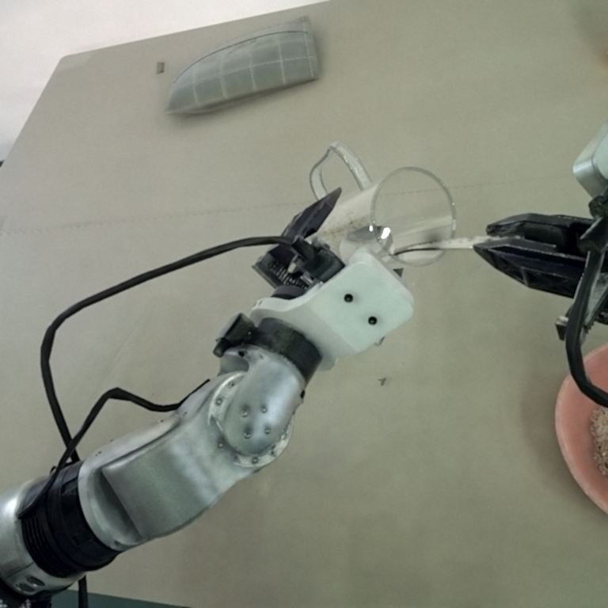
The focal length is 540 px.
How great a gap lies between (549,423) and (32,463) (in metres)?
0.47

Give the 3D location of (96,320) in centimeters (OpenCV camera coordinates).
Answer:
(-22.8, 1.8, 58.9)

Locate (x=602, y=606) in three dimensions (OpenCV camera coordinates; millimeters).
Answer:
(190, 192, 341)

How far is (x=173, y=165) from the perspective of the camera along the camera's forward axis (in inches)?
27.26

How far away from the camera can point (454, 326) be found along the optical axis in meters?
0.47

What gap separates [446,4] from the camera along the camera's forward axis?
708mm

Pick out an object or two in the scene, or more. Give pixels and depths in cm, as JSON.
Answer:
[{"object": "grey checked cloth", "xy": [227, 78], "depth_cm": 69.6}]

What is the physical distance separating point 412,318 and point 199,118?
0.43 m

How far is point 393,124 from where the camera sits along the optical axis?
61.9cm

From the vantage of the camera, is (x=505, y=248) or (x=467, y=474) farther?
(x=467, y=474)

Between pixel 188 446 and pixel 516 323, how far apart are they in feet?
0.99

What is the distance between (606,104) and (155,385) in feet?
1.76

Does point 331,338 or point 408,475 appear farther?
point 408,475

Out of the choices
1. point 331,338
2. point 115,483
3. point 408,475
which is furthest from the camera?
point 408,475

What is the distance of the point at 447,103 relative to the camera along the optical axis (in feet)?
2.01

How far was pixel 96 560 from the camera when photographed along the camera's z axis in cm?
29.2

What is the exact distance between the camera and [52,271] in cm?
65.1

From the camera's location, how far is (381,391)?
0.46 m
